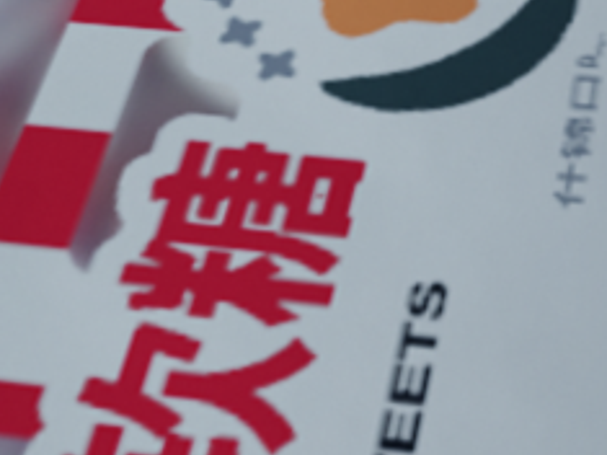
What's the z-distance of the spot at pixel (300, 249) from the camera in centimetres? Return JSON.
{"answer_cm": 13.3}
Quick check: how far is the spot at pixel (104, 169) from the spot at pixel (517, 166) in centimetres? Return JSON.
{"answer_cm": 3.5}
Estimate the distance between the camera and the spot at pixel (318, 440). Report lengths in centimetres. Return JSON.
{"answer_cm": 12.2}
